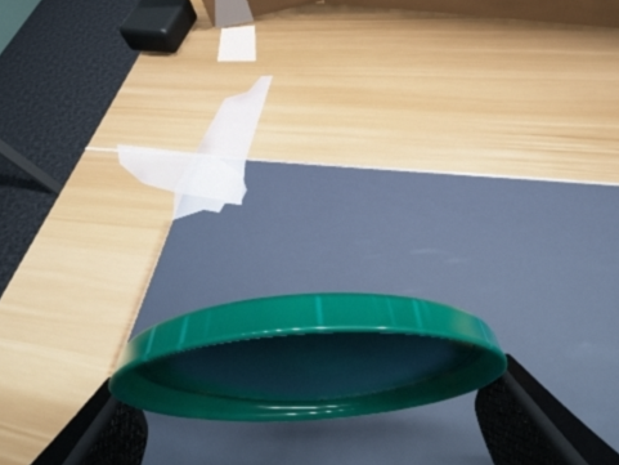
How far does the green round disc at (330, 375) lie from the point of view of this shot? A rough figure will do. The depth is 4 inches.
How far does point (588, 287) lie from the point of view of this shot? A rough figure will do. The depth is 7 inches.
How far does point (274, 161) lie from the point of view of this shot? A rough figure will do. The depth is 10 inches.
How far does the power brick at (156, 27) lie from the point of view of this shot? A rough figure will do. The depth is 12 inches.
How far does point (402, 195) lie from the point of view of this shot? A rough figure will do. The depth is 9 inches.
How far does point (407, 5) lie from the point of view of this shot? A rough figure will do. The depth is 11 inches.
